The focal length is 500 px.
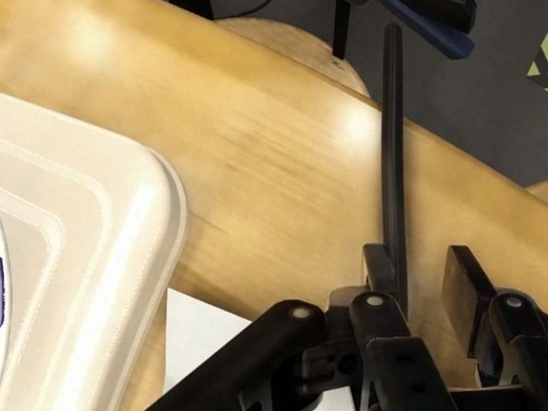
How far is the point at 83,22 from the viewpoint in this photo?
0.759 feet

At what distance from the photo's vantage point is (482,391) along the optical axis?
8.8 cm

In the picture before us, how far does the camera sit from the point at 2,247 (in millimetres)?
162

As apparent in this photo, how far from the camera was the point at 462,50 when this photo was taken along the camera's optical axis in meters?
0.392

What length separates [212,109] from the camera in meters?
0.210

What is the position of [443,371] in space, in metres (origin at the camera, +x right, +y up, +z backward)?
(0.064, -0.062, -0.172)

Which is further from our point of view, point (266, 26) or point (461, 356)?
point (266, 26)

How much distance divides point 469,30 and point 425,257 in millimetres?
263

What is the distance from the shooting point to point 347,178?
197 mm

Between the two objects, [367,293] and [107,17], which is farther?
[107,17]

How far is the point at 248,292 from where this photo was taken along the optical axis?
18.6 cm

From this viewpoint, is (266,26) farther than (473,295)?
Yes

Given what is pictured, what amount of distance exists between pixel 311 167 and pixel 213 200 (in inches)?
1.61

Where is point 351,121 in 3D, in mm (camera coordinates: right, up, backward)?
(32, 35, -204)

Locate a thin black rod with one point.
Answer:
[394, 221]

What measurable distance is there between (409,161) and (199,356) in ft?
0.368

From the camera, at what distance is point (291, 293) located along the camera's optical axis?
0.608 feet
